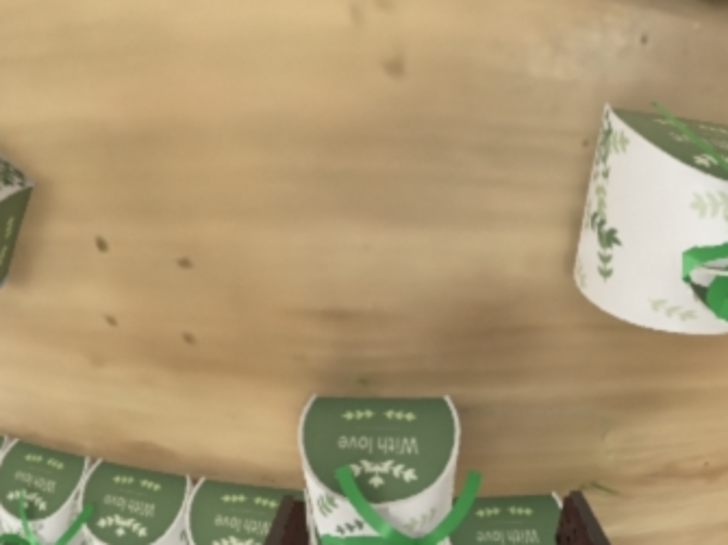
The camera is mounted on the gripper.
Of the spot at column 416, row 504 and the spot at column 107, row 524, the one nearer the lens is the spot at column 416, row 504.
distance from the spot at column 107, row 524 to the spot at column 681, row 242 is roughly 32cm
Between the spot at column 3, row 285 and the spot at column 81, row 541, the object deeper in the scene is the spot at column 81, row 541.
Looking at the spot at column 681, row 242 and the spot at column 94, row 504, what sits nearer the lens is the spot at column 681, row 242.
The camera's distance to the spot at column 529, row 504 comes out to 28cm.
